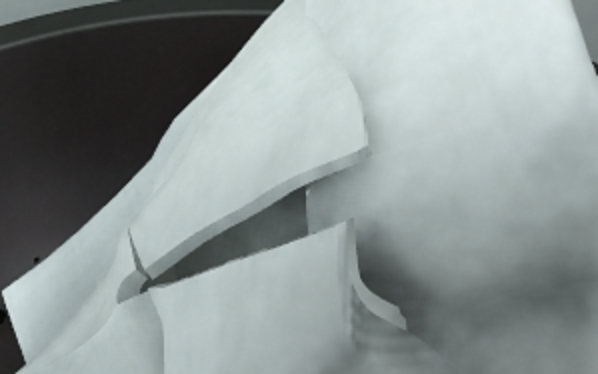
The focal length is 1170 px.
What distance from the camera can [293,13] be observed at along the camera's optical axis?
16.7 centimetres

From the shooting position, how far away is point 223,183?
0.465ft

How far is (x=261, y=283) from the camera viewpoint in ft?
0.441

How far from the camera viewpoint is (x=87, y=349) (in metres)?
0.163

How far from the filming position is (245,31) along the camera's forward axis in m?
0.263

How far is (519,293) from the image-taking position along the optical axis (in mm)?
148

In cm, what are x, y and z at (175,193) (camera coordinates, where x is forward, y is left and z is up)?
(14.6, 1.5, -0.1)

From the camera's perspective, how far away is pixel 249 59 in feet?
0.539

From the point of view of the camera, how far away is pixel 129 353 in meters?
0.151

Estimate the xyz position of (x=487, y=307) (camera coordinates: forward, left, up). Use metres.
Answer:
(0.148, -0.023, -0.015)

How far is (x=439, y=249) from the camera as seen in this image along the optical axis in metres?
0.143

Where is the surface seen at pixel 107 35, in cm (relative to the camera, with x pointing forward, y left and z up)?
(25.8, 4.3, 3.4)
